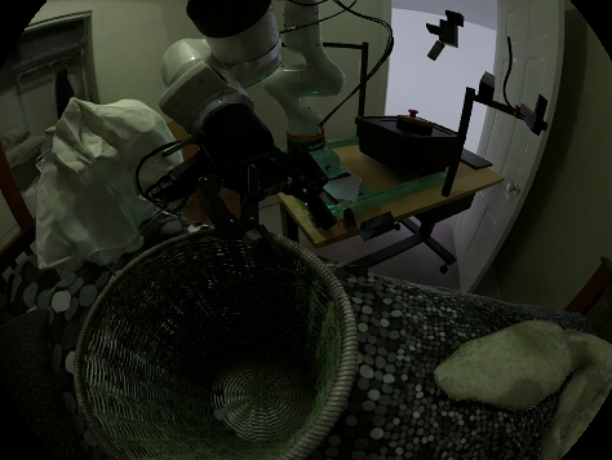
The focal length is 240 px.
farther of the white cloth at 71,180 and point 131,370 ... white cloth at 71,180
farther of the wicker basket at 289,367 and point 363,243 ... point 363,243
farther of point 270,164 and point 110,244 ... point 110,244
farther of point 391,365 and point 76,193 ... point 391,365
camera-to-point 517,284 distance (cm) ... 103.4
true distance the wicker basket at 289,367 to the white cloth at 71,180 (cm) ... 49.1
